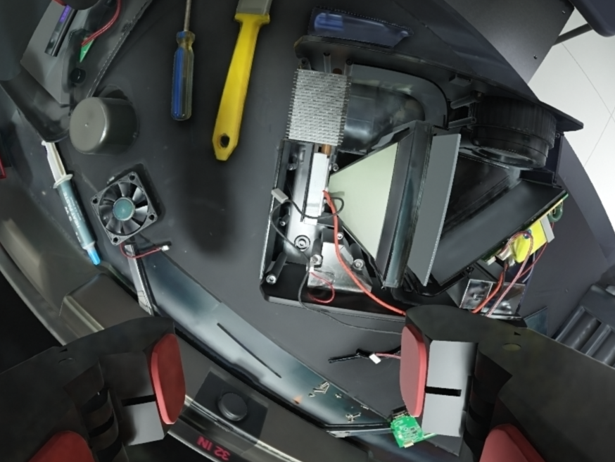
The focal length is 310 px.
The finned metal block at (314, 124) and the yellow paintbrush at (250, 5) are 0.122 meters apart.
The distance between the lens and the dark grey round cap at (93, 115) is 0.189 meters.
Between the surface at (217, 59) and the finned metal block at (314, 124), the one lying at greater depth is the surface at (217, 59).
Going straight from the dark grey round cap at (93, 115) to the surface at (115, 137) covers 0.028 meters.
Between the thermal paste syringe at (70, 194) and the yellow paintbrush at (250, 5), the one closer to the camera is the yellow paintbrush.
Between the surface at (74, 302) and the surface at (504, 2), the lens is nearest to the surface at (74, 302).
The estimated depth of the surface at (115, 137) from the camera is 0.208 meters.
